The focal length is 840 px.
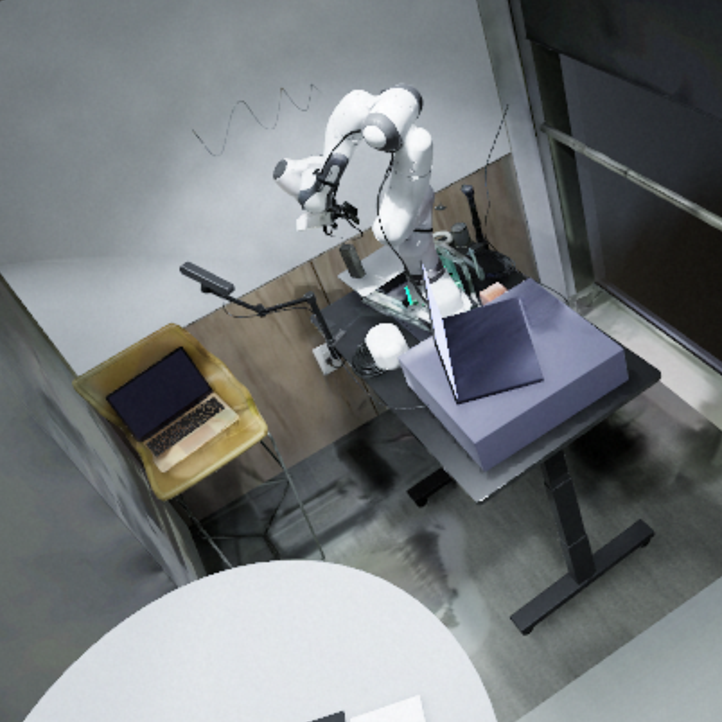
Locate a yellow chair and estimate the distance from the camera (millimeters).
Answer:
(209, 458), 2870 millimeters

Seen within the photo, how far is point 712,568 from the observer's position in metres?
2.81

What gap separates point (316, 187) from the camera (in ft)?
7.99

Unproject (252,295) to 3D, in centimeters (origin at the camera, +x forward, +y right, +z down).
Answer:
(322.0, -40.7, -24.8)

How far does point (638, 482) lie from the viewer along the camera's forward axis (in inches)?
123.57

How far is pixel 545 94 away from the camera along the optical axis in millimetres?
3315

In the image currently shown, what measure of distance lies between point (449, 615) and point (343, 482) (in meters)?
0.81

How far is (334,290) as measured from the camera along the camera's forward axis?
3.36m

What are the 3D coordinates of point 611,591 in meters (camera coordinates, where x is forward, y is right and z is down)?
(2.866, 0.861, 0.793)

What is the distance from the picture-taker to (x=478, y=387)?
7.308 feet

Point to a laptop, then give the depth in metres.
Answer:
(158, 417), 3.034 metres

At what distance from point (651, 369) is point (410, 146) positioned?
2.909 feet

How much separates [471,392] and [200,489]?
69.15 inches

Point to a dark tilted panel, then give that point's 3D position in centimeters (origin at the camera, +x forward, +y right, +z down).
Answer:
(484, 347), at (233.0, 34.3, -3.8)

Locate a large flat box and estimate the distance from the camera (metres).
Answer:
(588,374), 2.166 metres

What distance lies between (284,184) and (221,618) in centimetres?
125.8

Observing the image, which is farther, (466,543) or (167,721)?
(466,543)

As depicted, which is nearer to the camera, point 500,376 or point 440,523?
point 500,376

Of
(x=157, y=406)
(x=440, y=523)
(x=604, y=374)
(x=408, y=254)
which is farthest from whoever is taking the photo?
(x=440, y=523)

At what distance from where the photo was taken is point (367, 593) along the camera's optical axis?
6.324 feet

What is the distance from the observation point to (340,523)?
11.329 ft
